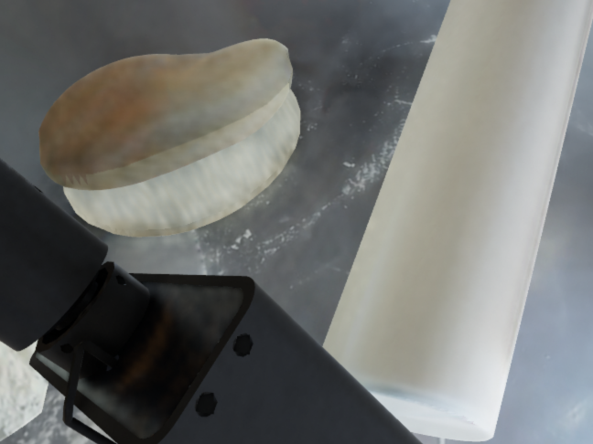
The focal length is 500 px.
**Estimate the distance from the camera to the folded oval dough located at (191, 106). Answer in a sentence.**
The camera sees the folded oval dough located at (191, 106) at a depth of 0.272 m.

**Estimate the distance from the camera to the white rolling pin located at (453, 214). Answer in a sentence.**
The camera sees the white rolling pin located at (453, 214) at a depth of 0.243 m.

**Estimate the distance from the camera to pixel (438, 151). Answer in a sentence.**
The camera sees pixel (438, 151) at a depth of 0.266 m.

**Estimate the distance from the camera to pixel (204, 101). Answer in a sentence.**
The camera sees pixel (204, 101) at a depth of 0.275 m.

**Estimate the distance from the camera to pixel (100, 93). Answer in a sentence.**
The camera sees pixel (100, 93) at a depth of 0.272 m.

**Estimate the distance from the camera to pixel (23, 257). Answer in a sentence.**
The camera sees pixel (23, 257) at a depth of 0.133 m.

